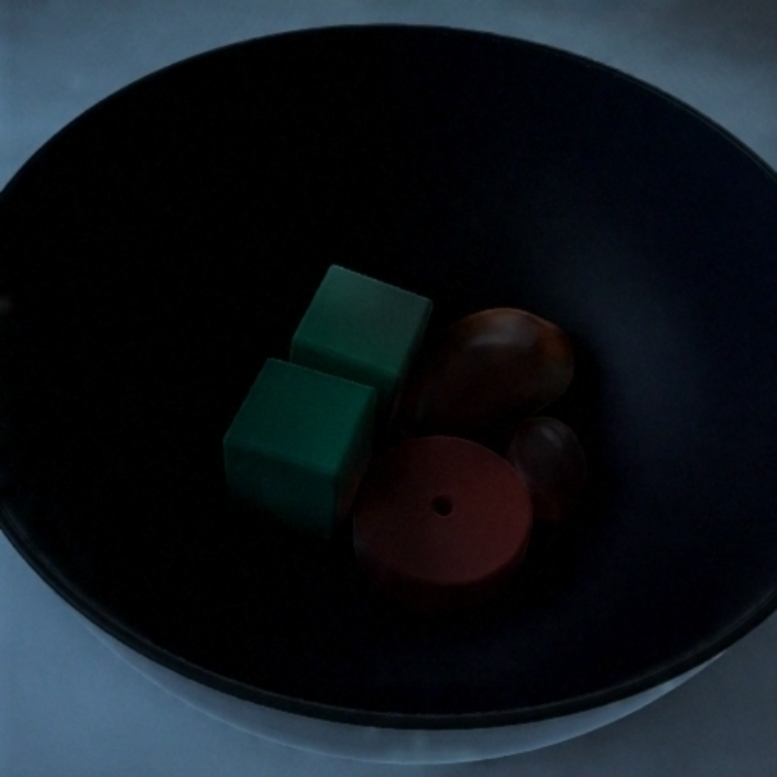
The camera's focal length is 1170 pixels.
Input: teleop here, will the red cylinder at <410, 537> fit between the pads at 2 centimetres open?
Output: No
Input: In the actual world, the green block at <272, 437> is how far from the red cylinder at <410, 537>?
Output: About 3.5 centimetres
